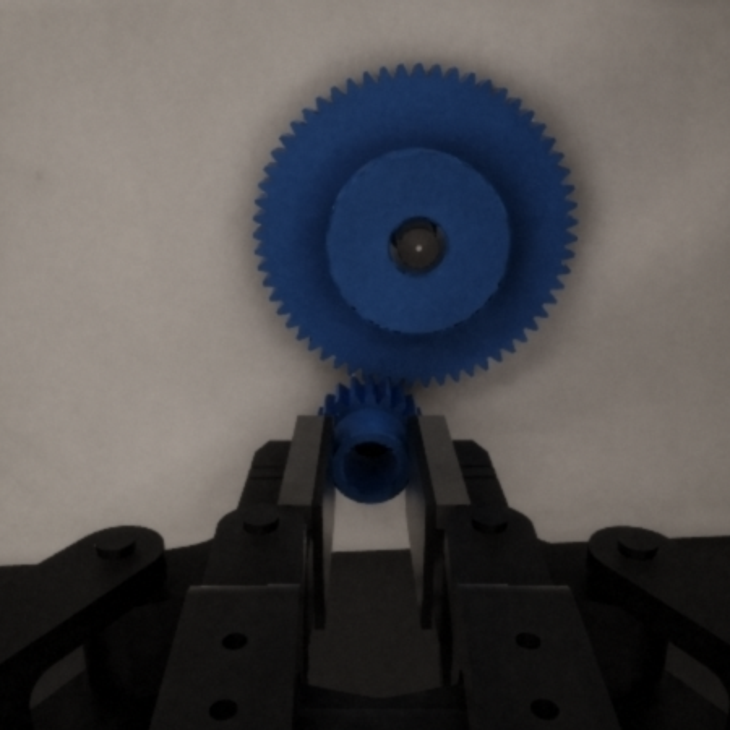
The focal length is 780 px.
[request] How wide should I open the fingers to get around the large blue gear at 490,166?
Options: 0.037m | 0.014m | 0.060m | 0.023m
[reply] 0.060m
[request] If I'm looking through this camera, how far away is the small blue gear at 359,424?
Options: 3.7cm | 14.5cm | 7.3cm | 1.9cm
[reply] 14.5cm
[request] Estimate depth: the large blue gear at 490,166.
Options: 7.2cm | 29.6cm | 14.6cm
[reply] 14.6cm
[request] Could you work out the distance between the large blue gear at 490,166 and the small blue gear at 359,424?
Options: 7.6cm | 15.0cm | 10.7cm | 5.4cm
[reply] 5.4cm
